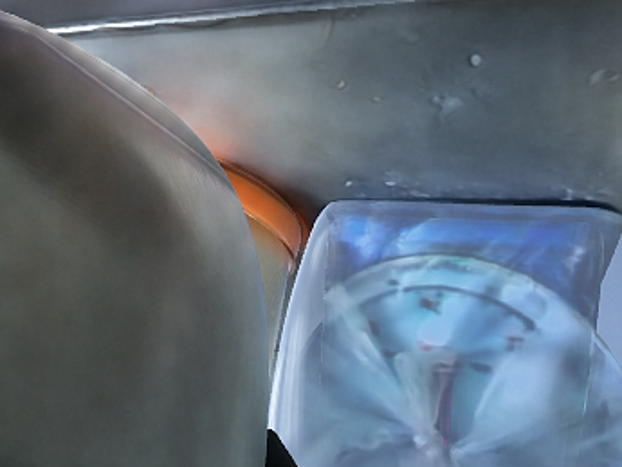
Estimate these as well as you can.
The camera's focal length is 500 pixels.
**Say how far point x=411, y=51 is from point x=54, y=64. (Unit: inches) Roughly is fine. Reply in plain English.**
The distance separating point x=411, y=51 and point x=54, y=64 is roughly 5 inches.

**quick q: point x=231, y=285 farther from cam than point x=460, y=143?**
no

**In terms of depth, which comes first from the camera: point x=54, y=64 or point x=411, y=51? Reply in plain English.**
In the comparison between point x=54, y=64 and point x=411, y=51, the closer to the camera is point x=54, y=64.

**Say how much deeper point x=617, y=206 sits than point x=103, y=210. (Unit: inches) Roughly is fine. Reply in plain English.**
Measured from the camera, point x=617, y=206 sits behind point x=103, y=210 by 6 inches.

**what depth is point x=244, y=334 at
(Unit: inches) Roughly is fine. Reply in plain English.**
The depth at point x=244, y=334 is 3 inches.

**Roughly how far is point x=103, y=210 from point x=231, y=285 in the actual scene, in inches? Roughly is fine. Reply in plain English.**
Going straight from point x=103, y=210 to point x=231, y=285 covers 1 inch.

